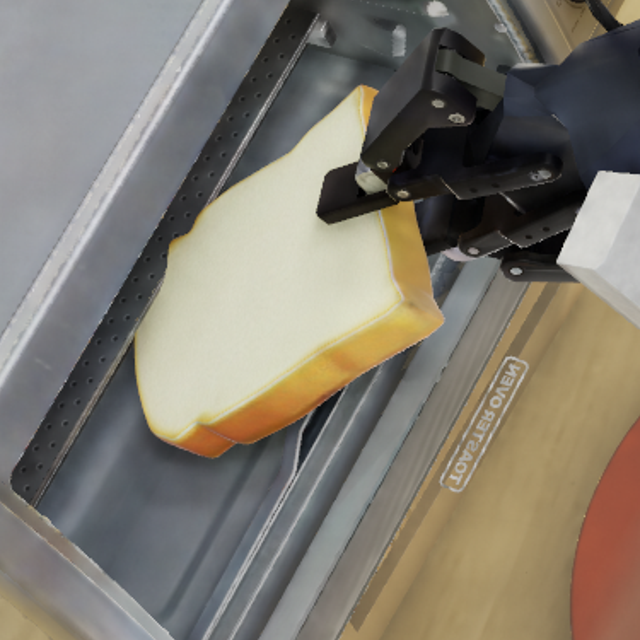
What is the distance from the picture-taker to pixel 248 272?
1131 mm

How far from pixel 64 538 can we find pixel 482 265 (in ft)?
0.761

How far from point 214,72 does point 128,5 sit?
1.68 inches

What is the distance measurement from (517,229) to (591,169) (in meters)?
0.069

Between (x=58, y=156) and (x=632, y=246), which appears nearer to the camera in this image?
(x=632, y=246)

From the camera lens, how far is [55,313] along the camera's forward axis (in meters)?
0.993

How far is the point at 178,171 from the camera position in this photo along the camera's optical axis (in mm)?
1025

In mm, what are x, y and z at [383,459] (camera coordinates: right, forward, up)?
(24, 1122, -53)

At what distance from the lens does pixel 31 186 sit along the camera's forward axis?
40.13 inches

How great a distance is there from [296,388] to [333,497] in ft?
0.168

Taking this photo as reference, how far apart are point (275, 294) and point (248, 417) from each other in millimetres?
47

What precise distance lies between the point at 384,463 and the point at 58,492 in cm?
13.8

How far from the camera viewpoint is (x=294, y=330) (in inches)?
43.19

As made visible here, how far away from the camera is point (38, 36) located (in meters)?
1.056

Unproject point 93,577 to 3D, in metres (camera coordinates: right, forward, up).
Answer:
(-0.078, 1.016, -0.088)

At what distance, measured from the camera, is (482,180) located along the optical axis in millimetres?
1042

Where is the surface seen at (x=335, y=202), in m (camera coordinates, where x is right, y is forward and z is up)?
(0.006, 1.092, 0.043)

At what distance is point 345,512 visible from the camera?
111.4 cm

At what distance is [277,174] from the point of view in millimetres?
1142
